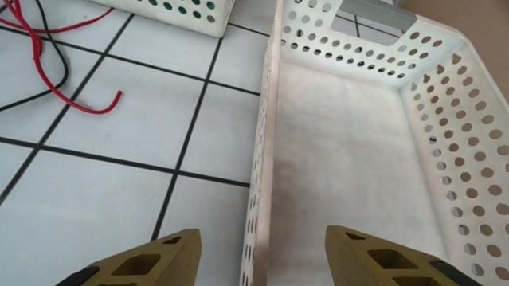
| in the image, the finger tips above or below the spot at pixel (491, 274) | Above. |
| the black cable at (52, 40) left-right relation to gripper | Left. |
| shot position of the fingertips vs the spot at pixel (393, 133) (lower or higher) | Lower. |
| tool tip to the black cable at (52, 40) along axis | 13 cm. |
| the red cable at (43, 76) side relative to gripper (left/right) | Left. |
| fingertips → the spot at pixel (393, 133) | 22 cm. |
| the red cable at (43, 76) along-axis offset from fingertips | 9 cm. |
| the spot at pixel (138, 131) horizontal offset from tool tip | 11 cm to the left. |
